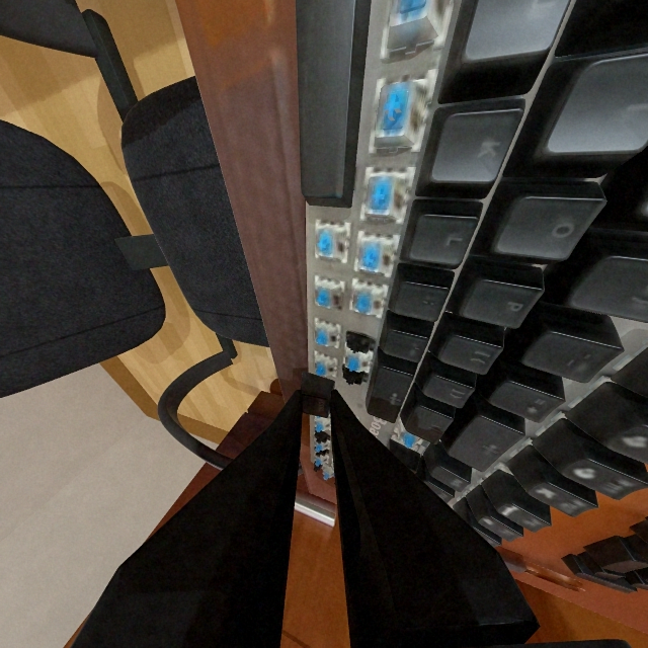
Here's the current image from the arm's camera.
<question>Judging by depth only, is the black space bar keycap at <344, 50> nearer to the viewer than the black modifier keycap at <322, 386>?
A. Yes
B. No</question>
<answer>A. Yes</answer>
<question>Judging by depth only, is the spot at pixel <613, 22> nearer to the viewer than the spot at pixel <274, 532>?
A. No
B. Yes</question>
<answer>B. Yes</answer>
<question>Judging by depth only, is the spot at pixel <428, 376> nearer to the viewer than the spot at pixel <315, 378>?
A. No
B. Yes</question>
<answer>B. Yes</answer>
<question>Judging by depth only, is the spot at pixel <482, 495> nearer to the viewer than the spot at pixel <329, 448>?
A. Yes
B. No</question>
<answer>A. Yes</answer>
